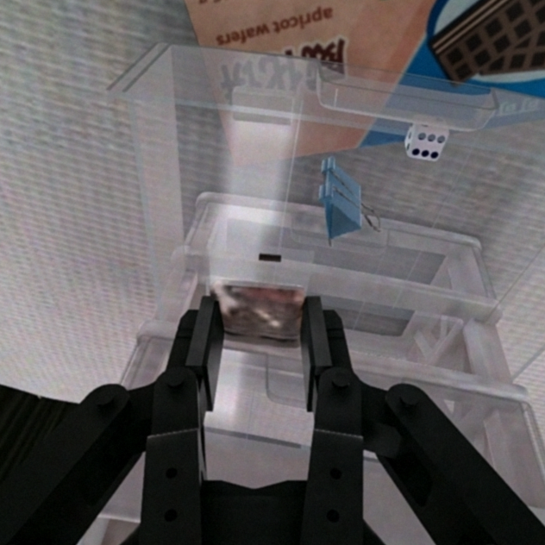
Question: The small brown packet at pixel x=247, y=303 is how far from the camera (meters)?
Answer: 0.150 m

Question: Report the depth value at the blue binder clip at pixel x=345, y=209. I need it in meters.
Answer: 0.184 m

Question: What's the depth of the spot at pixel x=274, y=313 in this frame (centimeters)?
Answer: 15.2 cm

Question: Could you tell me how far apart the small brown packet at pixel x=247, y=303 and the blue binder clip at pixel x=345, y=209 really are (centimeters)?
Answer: 6.6 cm

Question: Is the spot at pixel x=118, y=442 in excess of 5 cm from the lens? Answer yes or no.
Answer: yes

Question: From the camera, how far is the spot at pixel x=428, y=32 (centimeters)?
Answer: 18.1 cm

